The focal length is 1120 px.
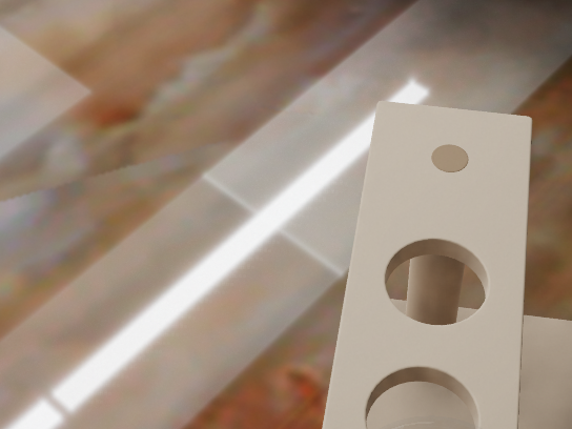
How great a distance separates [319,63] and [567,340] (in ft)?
0.42

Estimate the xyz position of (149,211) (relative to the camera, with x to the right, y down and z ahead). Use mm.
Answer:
(-40, -1, 334)

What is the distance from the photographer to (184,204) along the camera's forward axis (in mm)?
335

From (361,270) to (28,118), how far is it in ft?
0.58

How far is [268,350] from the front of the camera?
0.30 m

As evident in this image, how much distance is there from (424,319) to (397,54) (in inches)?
5.04

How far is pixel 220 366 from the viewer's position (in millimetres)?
301

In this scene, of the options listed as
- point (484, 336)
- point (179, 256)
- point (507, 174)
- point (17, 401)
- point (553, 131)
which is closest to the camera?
point (484, 336)

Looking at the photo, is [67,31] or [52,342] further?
[67,31]

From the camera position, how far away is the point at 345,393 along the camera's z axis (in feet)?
0.65

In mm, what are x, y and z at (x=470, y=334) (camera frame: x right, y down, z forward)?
(34, 22, 206)

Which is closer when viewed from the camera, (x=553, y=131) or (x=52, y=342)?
(x=52, y=342)

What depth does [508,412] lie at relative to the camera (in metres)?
0.20

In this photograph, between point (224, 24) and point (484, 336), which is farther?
point (224, 24)

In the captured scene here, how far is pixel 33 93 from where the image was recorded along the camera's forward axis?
36.5cm

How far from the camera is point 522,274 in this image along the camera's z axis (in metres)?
0.21

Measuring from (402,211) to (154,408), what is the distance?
10.4 cm

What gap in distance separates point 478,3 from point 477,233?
0.606 ft

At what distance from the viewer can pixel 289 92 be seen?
0.36 meters

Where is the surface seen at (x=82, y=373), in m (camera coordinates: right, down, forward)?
(-0.054, 0.042, 0.301)

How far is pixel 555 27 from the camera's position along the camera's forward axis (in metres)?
0.38

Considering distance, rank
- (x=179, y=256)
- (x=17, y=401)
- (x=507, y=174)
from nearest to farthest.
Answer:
(x=507, y=174) < (x=17, y=401) < (x=179, y=256)

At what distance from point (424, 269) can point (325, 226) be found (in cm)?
7.7
